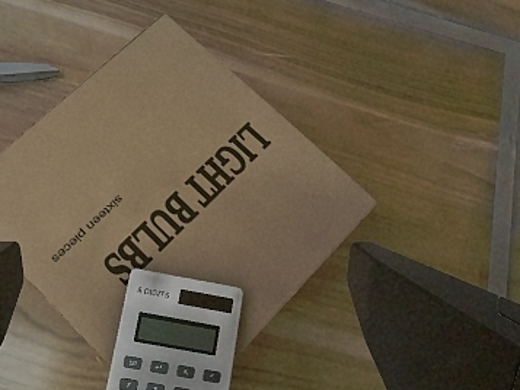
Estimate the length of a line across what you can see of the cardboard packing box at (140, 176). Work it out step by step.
Real size ≈ 15.2 cm
Edges: (65, 96), (273, 316)
Apparent size = √((273 − 65)² + (316 − 96)²) = 303 px
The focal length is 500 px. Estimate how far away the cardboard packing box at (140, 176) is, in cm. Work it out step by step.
Depth = focal length × real size / apparent size = 500 × 15.2 / 303 = 25.1 cm
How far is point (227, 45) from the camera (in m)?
0.374
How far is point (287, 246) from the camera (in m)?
0.251
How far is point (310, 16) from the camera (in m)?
0.390
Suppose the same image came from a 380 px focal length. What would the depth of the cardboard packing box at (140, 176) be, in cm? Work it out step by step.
Depth = focal length × real size / apparent size = 380 × 15.2 / 303 = 19.1 cm
